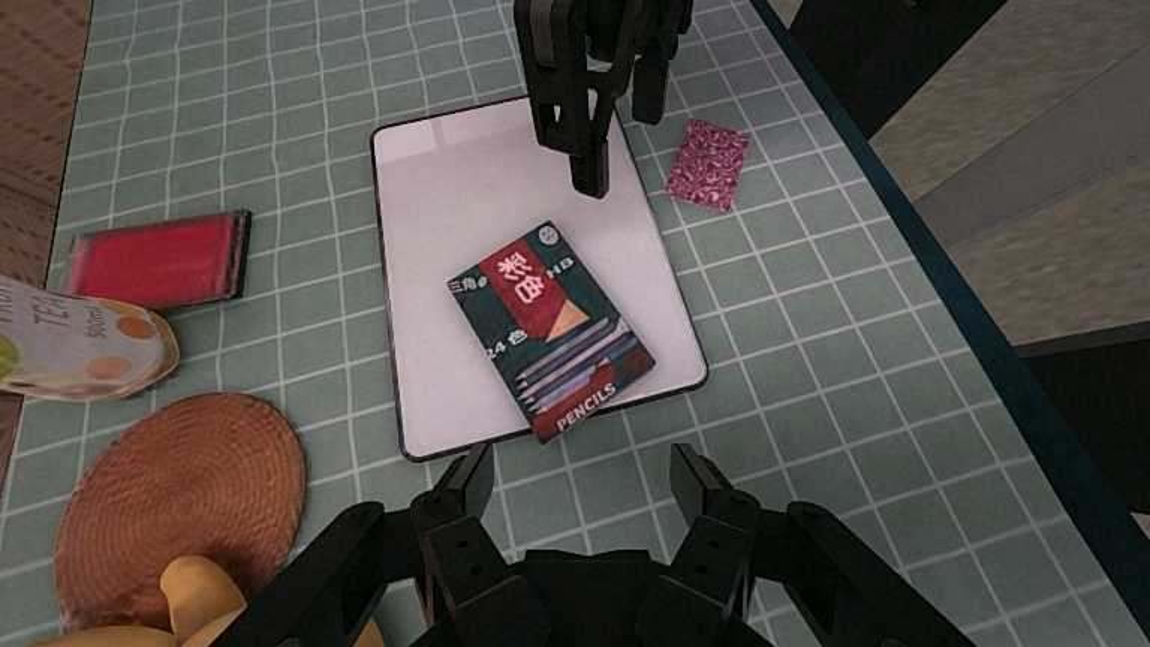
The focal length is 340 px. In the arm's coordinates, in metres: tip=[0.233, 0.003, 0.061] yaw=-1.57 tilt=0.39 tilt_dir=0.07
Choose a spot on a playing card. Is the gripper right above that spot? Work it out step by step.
Playing card: pixel (694, 175)
Spot straight below the gripper: (582, 448)
Offset right in the image: about 0.095 m
Offset up in the image: about 0.221 m
Image right, in the arm's axes = (cos(yaw), sin(yaw)) = (cos(-1.57), sin(-1.57)) = (0.001, -1.000)
Image up, in the arm's axes = (-sin(yaw), cos(yaw)) = (1.000, 0.001)
Move = offset right * image right + offset up * image up = 0.095 * (0.001, -1.000) + 0.221 * (1.000, 0.001) = (0.221, -0.095) m
Target = tip + move = (0.233, 0.003) + (0.221, -0.095) = (0.454, -0.092) m
Length of the move = sqrt(0.221^2 + (-0.095)^2) = 0.241 m
Lined up (within 0.02 m)? 0.241 >= 0.02, so no
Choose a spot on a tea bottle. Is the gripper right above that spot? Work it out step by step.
Tea bottle: pixel (111, 345)
Spot straight below the gripper: (582, 448)
Offset right in the image: about -0.302 m
Offset up in the image: about 0.063 m
Image right, in the arm's axes = (cos(yaw), sin(yaw)) = (cos(-1.57), sin(-1.57)) = (0.001, -1.000)
Image up, in the arm's axes = (-sin(yaw), cos(yaw)) = (1.000, 0.001)
Move = offset right * image right + offset up * image up = -0.302 * (0.001, -1.000) + 0.063 * (1.000, 0.001) = (0.063, 0.302) m
Target = tip + move = (0.233, 0.003) + (0.063, 0.302) = (0.296, 0.305) m
Length of the move = sqrt(0.063^2 + 0.302^2) = 0.309 m
Lined up (within 0.02 m)? 0.309 >= 0.02, so no
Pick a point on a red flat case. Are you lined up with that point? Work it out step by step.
Red flat case: pixel (101, 268)
Spot straight below the gripper: (582, 448)
Offset right in the image: about -0.388 m
Offset up in the image: about 0.135 m
Image right, in the arm's axes = (cos(yaw), sin(yaw)) = (cos(-1.57), sin(-1.57)) = (0.001, -1.000)
Image up, in the arm's axes = (-sin(yaw), cos(yaw)) = (1.000, 0.001)
Move = offset right * image right + offset up * image up = -0.388 * (0.001, -1.000) + 0.135 * (1.000, 0.001) = (0.135, 0.388) m
Target = tip + move = (0.233, 0.003) + (0.135, 0.388) = (0.368, 0.391) m
Length of the move = sqrt(0.135^2 + 0.388^2) = 0.411 m
Lined up (within 0.02 m)? 0.411 >= 0.02, so no
